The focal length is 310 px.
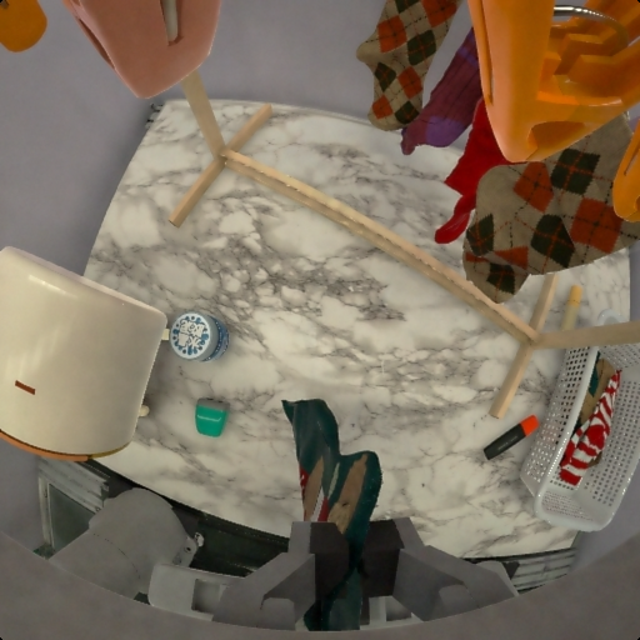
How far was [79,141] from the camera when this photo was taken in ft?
1.18

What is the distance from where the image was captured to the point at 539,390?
0.43 meters

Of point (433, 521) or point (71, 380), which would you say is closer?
point (71, 380)

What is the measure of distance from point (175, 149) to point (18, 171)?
289 millimetres

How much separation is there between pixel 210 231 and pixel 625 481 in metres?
0.86

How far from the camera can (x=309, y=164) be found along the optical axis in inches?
18.37

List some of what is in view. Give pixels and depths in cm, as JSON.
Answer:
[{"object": "white plastic basket", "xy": [598, 523], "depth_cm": 30.7}, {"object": "wooden stand", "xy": [308, 199], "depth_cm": 44.4}]

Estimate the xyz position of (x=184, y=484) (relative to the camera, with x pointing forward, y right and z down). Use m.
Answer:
(0.407, -0.213, 0.258)

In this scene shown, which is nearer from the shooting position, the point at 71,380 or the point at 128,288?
the point at 71,380

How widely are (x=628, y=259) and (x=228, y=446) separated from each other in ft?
3.06

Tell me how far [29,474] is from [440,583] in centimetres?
73.5

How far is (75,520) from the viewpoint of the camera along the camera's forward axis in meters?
0.39

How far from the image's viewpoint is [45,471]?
0.40 m

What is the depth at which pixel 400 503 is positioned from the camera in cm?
41.1

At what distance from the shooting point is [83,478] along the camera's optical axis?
402 mm

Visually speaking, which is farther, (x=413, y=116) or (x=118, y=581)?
(x=413, y=116)

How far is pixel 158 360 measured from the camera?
1.404ft

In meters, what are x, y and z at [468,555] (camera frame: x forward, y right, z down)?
(0.398, 0.265, 0.422)
